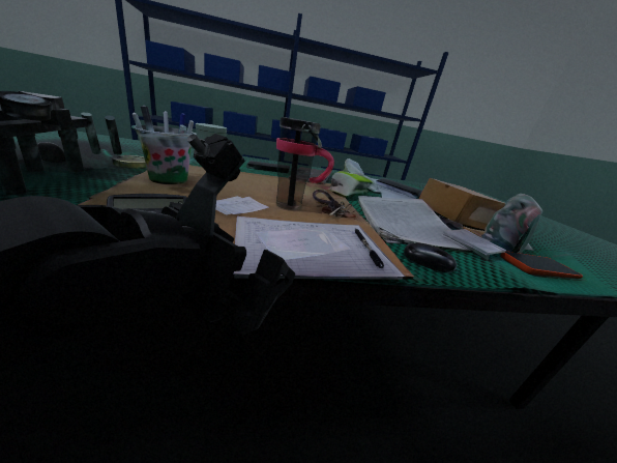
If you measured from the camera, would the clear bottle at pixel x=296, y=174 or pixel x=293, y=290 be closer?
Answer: Pixel x=293, y=290, by the look of it.
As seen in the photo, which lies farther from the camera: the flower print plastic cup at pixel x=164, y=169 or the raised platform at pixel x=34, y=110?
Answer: The flower print plastic cup is farther.
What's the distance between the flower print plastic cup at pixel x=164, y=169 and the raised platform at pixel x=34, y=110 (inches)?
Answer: Approximately 9.1 inches.
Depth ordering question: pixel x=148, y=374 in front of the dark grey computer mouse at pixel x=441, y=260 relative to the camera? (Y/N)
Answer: N.
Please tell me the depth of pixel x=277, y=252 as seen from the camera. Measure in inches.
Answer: Somewhere near 15.5 inches.
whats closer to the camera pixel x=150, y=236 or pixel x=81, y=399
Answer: Pixel x=150, y=236 is the nearer one.
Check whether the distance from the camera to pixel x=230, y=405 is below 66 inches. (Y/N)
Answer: Y.
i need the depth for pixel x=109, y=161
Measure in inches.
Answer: Its depth is about 28.9 inches.
